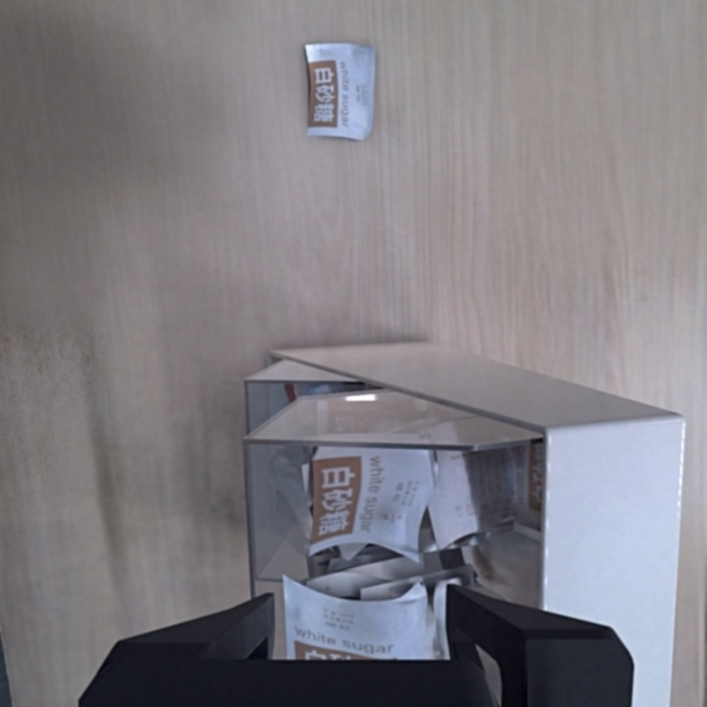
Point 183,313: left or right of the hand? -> Left
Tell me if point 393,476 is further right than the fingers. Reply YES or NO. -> YES
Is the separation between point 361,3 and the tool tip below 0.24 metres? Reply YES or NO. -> NO
